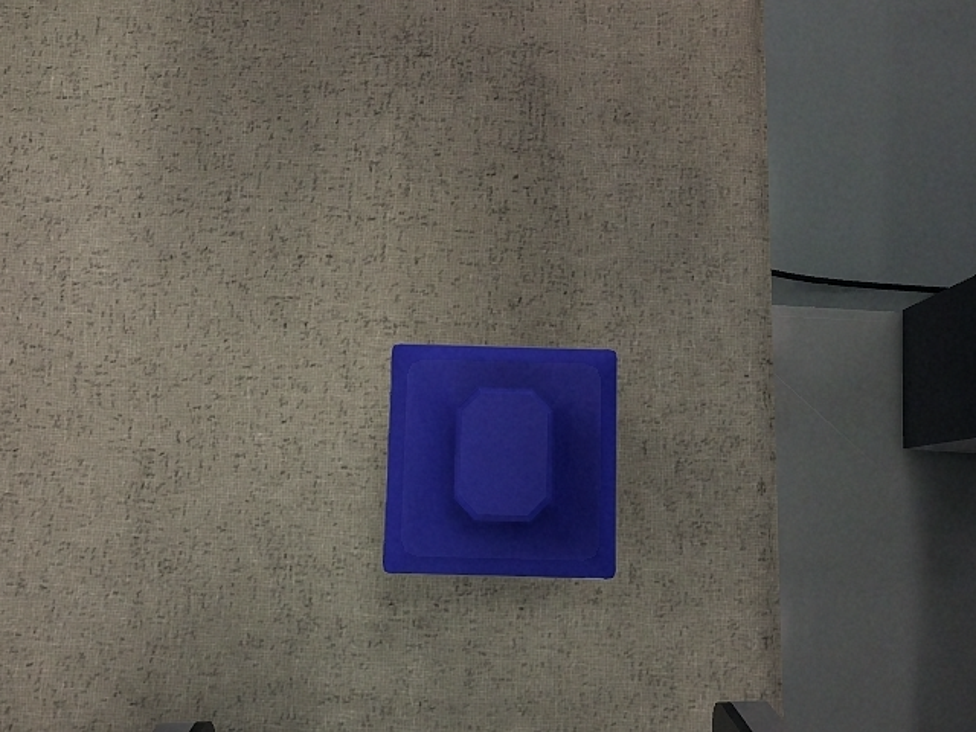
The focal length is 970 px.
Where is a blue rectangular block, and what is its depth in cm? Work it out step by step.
Pixel: (458, 432)
Edge pixels: (498, 576), (504, 346)
Size in pixels = √((504 - 498)² + (576 - 346)²) = 230 px
Physical size ≈ 4.4 cm
Depth = focal length · physical size / size in pixels = 970 · 4.4 / 230 = 18.6 cm
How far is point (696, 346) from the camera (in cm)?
26.7
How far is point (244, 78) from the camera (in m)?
0.279
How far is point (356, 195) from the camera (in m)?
0.273
